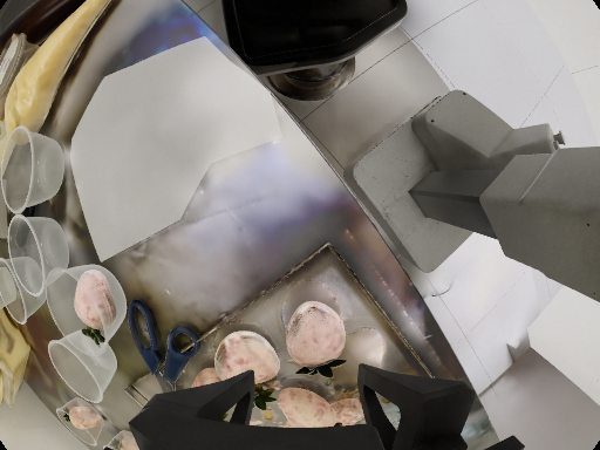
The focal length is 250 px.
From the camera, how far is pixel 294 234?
22.0cm

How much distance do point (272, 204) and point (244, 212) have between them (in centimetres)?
2.6

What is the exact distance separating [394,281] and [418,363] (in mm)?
119

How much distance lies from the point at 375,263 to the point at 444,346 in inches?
5.86

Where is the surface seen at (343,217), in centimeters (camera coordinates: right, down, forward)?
(3.8, -0.7, 21.8)

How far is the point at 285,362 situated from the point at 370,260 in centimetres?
13.9

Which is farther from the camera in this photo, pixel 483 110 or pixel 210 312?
pixel 483 110

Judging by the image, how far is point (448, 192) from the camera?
1.874 feet

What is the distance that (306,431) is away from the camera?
52 millimetres

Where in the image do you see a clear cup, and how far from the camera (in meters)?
(95, 284), 0.187 meters

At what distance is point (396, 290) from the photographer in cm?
22.9

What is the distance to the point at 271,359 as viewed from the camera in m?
0.22

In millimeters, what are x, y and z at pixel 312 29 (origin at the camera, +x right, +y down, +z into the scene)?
(25, -389, 403)

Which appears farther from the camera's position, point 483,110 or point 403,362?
point 483,110

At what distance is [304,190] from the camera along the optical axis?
0.21 meters

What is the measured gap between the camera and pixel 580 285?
0.695 ft

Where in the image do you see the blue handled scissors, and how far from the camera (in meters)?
(178, 365), 0.222 meters

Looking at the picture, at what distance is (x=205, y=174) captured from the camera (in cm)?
21.1

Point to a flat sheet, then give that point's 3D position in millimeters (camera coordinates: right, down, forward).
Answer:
[188, 113], at (-100, -100, 197)

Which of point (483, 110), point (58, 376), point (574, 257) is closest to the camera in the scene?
point (574, 257)
